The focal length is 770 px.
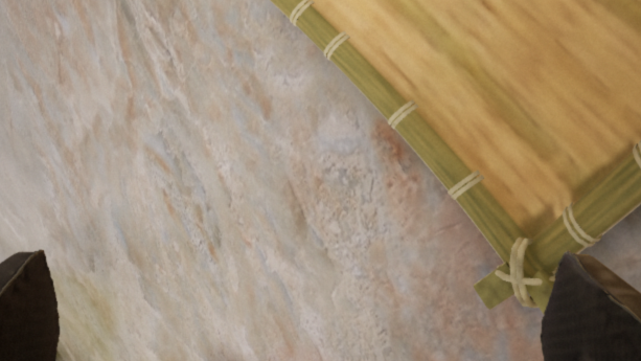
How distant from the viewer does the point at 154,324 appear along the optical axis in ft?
1.33

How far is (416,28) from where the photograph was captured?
0.628 ft

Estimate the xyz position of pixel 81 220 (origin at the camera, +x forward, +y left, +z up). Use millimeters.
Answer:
(433, 136, -22)

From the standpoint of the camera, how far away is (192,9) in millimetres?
282

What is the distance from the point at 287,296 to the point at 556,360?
0.21 meters

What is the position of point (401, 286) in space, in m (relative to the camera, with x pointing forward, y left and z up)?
(0.246, -0.026, -0.034)

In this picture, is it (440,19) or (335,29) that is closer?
(440,19)

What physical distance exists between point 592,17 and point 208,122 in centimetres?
17.4

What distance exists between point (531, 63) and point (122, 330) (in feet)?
1.10

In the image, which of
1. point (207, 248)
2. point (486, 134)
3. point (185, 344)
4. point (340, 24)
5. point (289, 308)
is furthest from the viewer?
point (185, 344)

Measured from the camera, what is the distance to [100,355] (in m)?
0.48

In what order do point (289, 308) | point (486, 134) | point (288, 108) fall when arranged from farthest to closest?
1. point (289, 308)
2. point (288, 108)
3. point (486, 134)

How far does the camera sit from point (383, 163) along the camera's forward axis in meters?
0.23

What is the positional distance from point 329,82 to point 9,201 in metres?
0.35

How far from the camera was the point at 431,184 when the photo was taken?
221mm

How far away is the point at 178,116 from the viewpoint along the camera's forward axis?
0.32 metres

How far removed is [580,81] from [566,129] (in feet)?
0.04

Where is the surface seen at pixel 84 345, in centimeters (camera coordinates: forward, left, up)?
(50.2, 15.5, -10.8)

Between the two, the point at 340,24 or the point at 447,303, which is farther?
the point at 447,303

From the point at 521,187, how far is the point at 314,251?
4.49 inches

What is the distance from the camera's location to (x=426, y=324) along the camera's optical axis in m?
0.24

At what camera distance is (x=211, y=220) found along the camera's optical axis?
323 millimetres

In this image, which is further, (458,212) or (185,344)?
(185,344)
